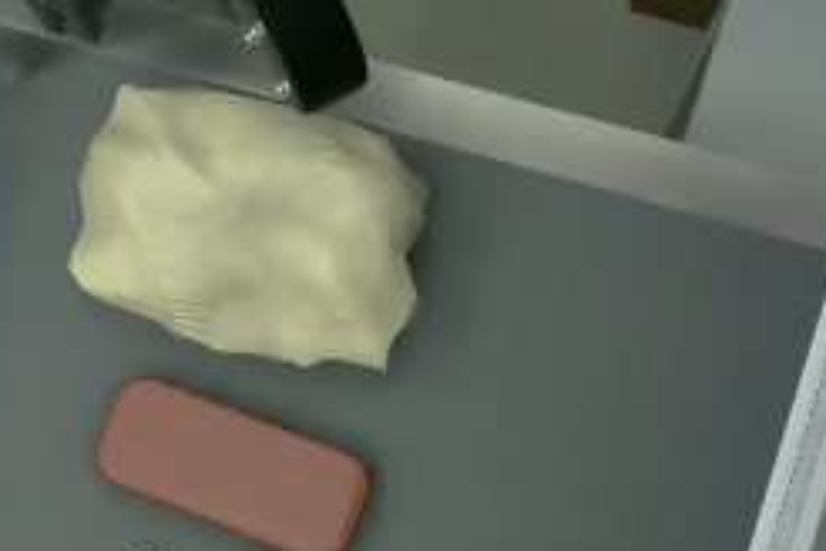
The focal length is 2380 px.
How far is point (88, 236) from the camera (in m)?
1.188
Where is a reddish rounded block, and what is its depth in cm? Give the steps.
Position in the image: (149, 421)
Endpoints: (107, 418), (362, 519)
Size in pixels = √((362 - 107)² + (519 - 418)²) = 274 px
True size ≈ 13.9 cm
Depth = focal length × true size / size in pixels = 2380 × 13.9 / 274 = 120.7 cm
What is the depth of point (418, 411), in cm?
121.2
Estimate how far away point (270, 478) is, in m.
1.205
